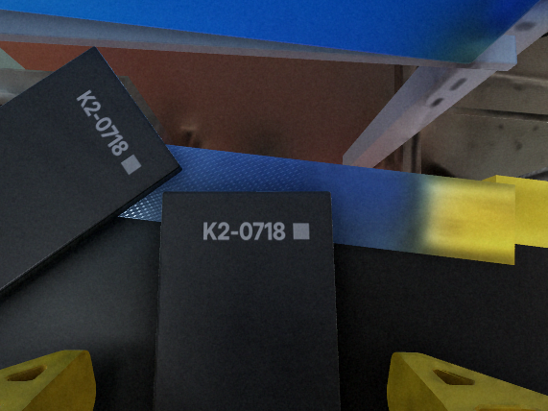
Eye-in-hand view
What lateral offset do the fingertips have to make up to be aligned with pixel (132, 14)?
Roughly 91 mm to the left for pixel (132, 14).
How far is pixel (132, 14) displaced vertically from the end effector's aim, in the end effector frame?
A correction of 65 mm up.
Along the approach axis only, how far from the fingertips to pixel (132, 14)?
Roughly 279 mm.
